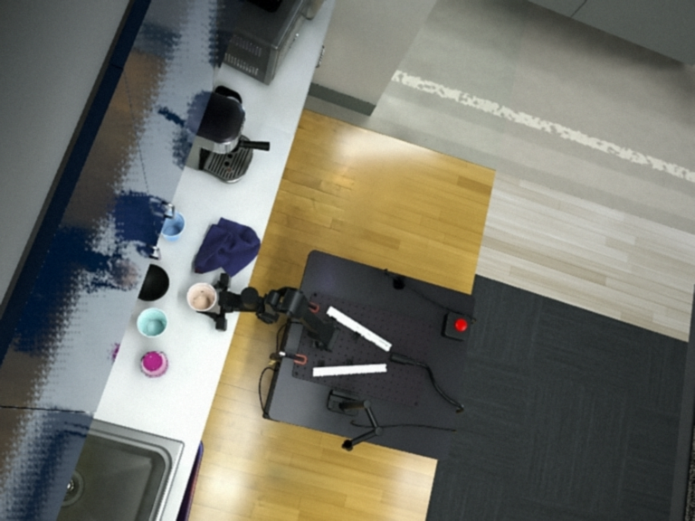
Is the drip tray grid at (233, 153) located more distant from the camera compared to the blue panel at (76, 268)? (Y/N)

Y

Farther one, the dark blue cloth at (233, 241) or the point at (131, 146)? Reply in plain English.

The dark blue cloth at (233, 241) is further.

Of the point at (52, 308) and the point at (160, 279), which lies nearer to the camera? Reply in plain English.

The point at (52, 308) is nearer.

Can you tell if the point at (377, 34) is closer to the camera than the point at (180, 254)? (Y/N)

N

